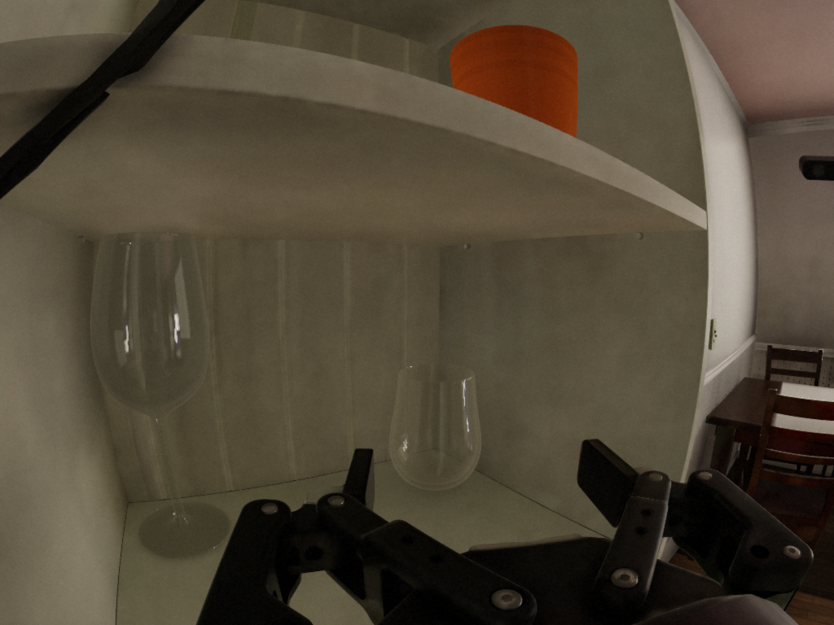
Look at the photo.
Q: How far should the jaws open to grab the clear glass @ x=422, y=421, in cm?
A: Looks like 8.3 centimeters.
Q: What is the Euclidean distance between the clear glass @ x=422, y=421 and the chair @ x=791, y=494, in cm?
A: About 186.8 centimeters, straight-line.
